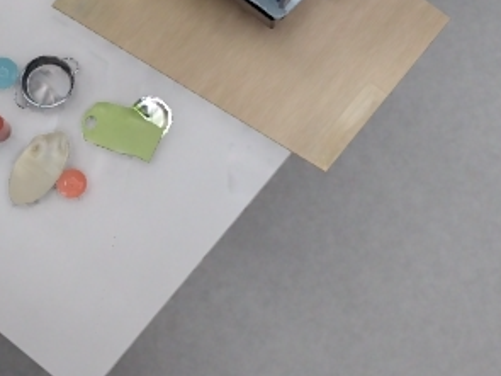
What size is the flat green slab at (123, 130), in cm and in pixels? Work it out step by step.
Real size: about 14.2 cm
Opposite edges: (84, 115), (157, 143)
Size in pixels = sqrt((157 - 84)^2 + (143 - 115)^2) = 78 px
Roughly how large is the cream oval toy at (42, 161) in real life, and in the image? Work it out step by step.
Real size: about 15.1 cm
Opposite edges: (15, 202), (62, 132)
Size in pixels = sqrt((62 - 15)^2 + (202 - 132)^2) = 84 px
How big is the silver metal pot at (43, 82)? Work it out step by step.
Real size: about 9.5 cm
Opposite edges: (20, 77), (72, 85)
Size in pixels = sqrt((72 - 20)^2 + (85 - 77)^2) = 53 px
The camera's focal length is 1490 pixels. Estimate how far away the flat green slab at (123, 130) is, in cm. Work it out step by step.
Depth = focal length * real size / size in pixels = 1490 * 14.2 / 78 = 271.3 cm
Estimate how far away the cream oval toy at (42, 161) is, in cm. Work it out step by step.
Depth = focal length * real size / size in pixels = 1490 * 15.1 / 84 = 267.8 cm
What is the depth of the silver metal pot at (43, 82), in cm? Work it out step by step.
Depth = focal length * real size / size in pixels = 1490 * 9.5 / 53 = 267.1 cm
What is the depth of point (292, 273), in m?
3.425
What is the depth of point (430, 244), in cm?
346.4
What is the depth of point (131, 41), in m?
2.752
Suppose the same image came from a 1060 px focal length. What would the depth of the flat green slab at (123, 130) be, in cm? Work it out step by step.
Depth = focal length * real size / size in pixels = 1060 * 14.2 / 78 = 193.0 cm
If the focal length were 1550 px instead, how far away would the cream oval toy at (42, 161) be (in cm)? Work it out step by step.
Depth = focal length * real size / size in pixels = 1550 * 15.1 / 84 = 278.6 cm
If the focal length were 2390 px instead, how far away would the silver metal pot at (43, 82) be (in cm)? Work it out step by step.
Depth = focal length * real size / size in pixels = 2390 * 9.5 / 53 = 428.4 cm
